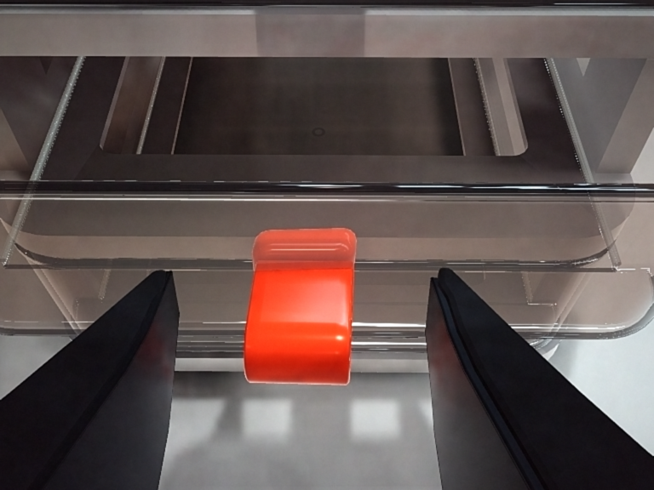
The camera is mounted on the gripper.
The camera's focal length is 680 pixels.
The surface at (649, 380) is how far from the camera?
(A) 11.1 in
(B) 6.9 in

B

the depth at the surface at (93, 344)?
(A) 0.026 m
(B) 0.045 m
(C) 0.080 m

C

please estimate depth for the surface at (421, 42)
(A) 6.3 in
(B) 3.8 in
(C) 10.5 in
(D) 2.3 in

B

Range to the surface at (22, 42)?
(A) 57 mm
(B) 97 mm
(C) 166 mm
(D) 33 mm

B

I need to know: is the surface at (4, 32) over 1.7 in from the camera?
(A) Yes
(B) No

A

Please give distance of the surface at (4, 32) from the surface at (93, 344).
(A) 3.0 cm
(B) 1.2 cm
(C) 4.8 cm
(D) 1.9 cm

C

